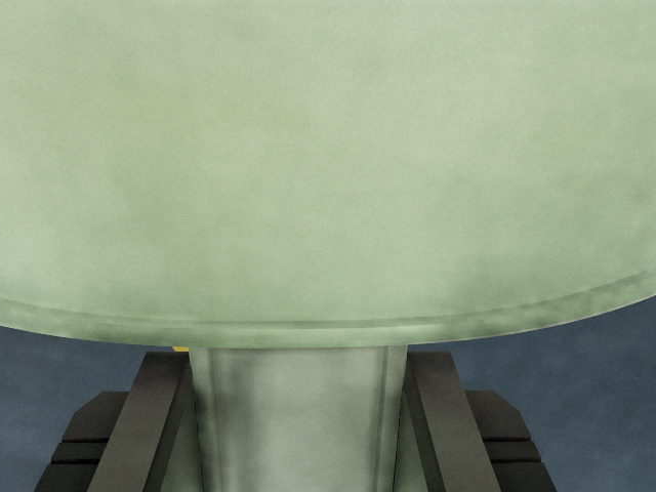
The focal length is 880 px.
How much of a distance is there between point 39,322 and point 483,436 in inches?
1.91

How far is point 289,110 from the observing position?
0.252ft

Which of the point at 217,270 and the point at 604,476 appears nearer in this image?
the point at 217,270

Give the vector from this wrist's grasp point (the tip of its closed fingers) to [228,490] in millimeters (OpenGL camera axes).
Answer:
(-9, -6, 0)

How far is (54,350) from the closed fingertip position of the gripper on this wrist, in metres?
0.119

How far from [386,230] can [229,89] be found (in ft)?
0.067

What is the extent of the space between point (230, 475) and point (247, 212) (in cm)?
3.8

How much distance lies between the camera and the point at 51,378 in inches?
8.39

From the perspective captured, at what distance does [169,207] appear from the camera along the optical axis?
3.24 inches

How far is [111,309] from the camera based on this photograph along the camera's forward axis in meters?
0.090

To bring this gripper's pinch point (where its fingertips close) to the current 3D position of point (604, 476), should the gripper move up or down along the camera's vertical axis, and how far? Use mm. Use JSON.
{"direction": "down", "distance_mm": 39}

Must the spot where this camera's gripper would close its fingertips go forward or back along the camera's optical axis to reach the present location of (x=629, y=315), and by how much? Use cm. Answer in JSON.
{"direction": "forward", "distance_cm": 10.5}

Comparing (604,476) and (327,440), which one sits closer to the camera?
(327,440)

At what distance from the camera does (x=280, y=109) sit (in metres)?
0.077

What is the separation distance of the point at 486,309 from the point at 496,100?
0.078ft

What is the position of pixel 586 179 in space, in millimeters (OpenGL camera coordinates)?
(24, 6, -82)

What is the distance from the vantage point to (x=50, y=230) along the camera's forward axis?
83 millimetres

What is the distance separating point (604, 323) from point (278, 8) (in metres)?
0.162

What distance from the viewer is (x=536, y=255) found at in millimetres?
87

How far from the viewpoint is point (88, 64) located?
0.074 metres

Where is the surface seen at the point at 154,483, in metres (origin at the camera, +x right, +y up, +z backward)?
(-0.016, -0.022, -0.080)

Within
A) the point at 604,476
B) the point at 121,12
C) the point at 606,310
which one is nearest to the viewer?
the point at 121,12

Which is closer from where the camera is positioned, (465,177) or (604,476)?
(465,177)

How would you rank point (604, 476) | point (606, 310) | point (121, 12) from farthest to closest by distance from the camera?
point (604, 476)
point (606, 310)
point (121, 12)

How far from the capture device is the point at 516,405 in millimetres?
226

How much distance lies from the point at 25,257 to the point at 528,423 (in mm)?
172

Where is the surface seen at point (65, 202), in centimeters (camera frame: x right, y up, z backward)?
(-2.4, 0.4, -8.2)
